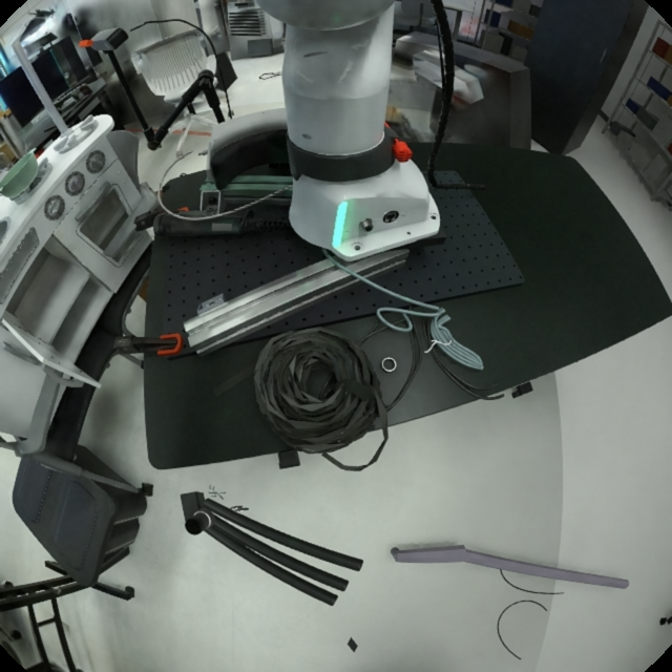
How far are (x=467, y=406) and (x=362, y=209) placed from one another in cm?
101.0

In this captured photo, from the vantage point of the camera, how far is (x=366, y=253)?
40.1cm

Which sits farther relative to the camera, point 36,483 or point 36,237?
point 36,483

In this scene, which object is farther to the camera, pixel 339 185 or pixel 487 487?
pixel 487 487

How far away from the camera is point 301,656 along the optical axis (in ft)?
2.439

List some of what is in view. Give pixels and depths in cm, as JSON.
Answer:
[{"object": "cabinet door", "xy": [49, 364], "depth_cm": 39.6}, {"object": "light green pan", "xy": [19, 173], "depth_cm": 35.0}]

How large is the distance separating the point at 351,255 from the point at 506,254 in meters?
0.311

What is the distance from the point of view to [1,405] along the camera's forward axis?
433 millimetres

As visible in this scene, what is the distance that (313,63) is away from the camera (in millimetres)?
211

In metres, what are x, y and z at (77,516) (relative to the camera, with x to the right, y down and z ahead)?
(-0.881, 0.613, 0.685)

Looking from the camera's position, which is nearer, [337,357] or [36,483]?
[337,357]

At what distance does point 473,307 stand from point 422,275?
0.313ft

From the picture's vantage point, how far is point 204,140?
185.5 centimetres

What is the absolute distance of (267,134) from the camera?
45.3 cm

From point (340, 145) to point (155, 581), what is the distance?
1.497m

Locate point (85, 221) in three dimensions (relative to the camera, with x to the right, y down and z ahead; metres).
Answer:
(-0.616, -0.283, 0.564)

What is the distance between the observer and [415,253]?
487 millimetres

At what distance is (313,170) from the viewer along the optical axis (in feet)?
1.014
